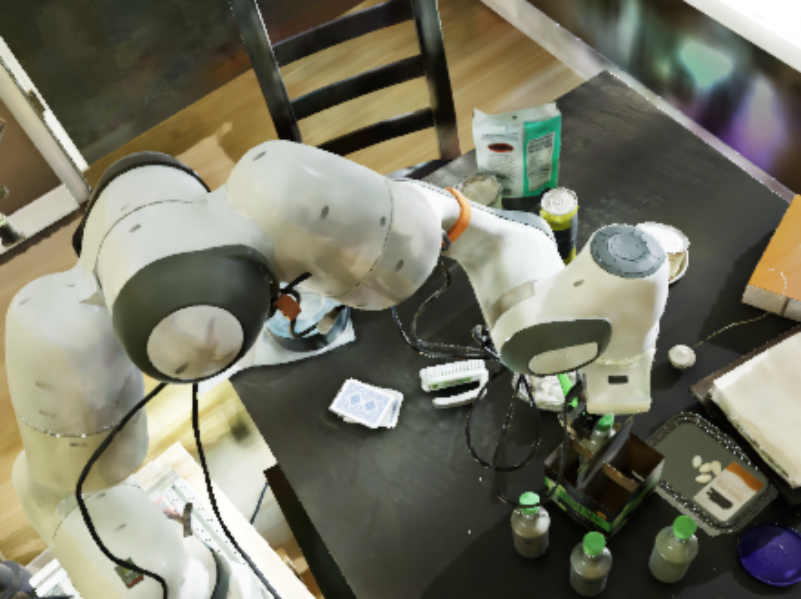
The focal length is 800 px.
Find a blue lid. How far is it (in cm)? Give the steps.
Location: (772, 552)
Edges: (773, 523), (773, 588)
Span in pixels = 588 - 523 = 65 px
Real span ~ 9.0 cm
Distance = focal length * real span / span in pixels = 800 * 9.0 / 65 = 110.8 cm
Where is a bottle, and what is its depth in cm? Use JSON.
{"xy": [587, 569], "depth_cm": 101.6}
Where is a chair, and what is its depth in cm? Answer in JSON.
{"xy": [242, 6], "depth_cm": 159.8}
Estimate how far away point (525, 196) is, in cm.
146.3
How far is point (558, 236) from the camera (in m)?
1.289
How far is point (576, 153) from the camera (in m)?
1.485
